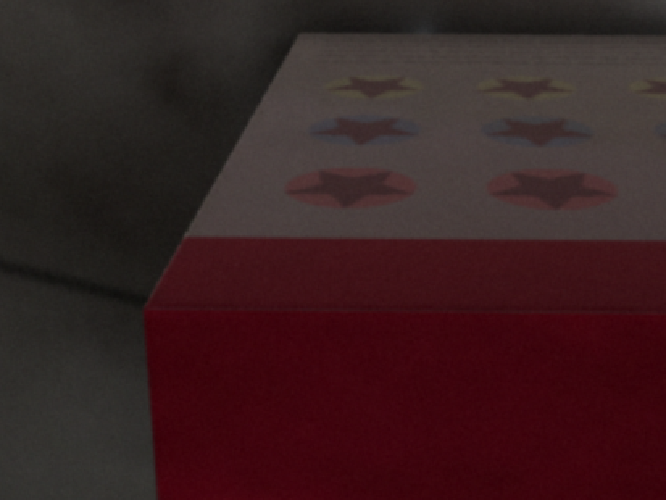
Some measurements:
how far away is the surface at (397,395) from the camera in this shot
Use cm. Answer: approximately 10 centimeters
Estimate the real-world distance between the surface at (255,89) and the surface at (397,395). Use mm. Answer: approximately 113 millimeters
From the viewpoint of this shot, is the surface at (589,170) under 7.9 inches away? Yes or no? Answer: yes
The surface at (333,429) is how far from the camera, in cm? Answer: approximately 10 centimeters
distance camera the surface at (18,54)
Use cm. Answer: approximately 20 centimeters
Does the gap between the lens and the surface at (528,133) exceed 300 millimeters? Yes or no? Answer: no
